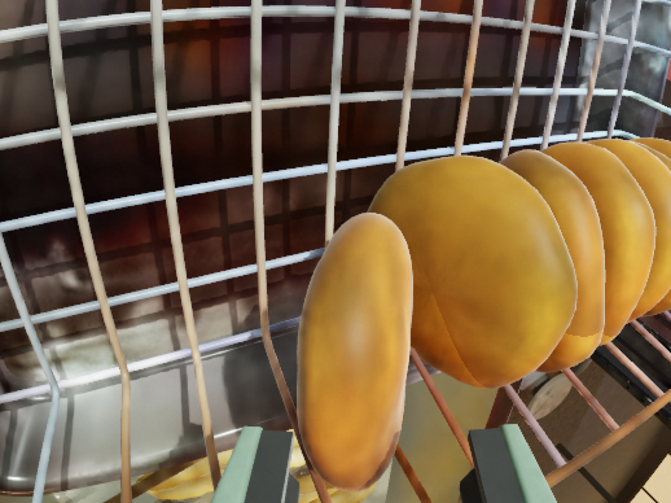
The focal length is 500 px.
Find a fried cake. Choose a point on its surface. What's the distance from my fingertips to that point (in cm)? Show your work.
Where the fingertips would meet: pixel (380, 460), depth ≈ 11.5 cm
Fried cake: pixel (332, 364), depth ≈ 11.7 cm
Forward = object depth - fingertip depth = 11.7 - 11.5 = 0.2 cm
Right of the fingertips ≈ -1.2 cm
Down from the fingertips ≈ -2.4 cm
Total distance = √(forward² + right² + down²) = √(0.2² + (-1.2)² + (-2.4)²) = 2.7 cm
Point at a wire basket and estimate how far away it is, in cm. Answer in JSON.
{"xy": [159, 88], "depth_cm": 12.8}
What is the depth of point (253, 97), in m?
0.144
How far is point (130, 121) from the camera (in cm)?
13.0
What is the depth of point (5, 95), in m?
0.138
